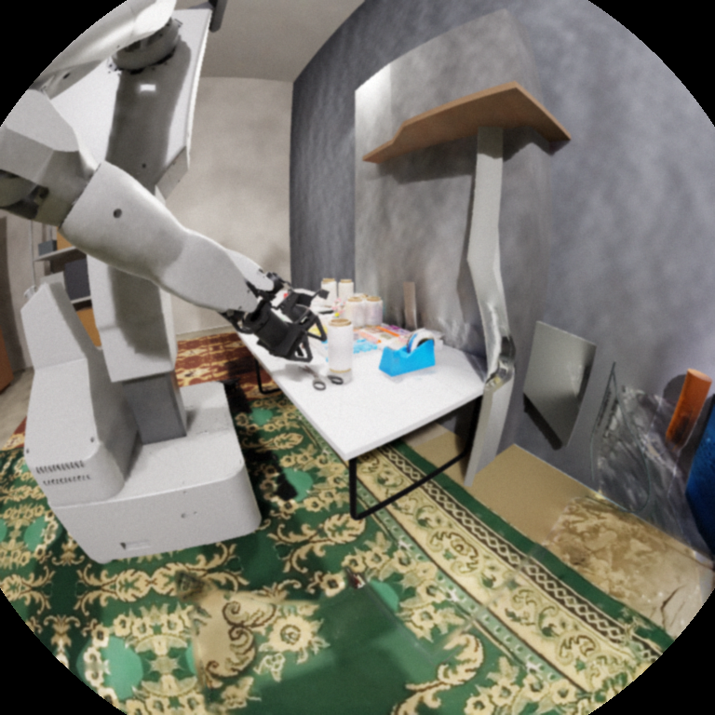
> Which of these two is further from the camera: the stretch film roll near (375, 312), the blue tape dispenser near (407, 360)?
the stretch film roll
> What is the Euclidean distance between the blue tape dispenser near (407, 360) and the stretch film roll near (375, 312)? [cm]
46.6 cm
> The spot at (354, 151) is how far from the camera? [cm]
149.0 cm
> Depth of the spot at (330, 674) from the viewer? [cm]
30.5 cm
> What distance is the spot at (446, 649) from the camera at? [cm]
34.3 cm
> Nearer to camera: the spot at (365, 93), or the spot at (76, 223)?
the spot at (76, 223)
> How far is the spot at (640, 427) located from the spot at (76, 223)? [cm]
119.4 cm
> What distance separates the spot at (454, 80) from the camera? [cm]
64.8 cm
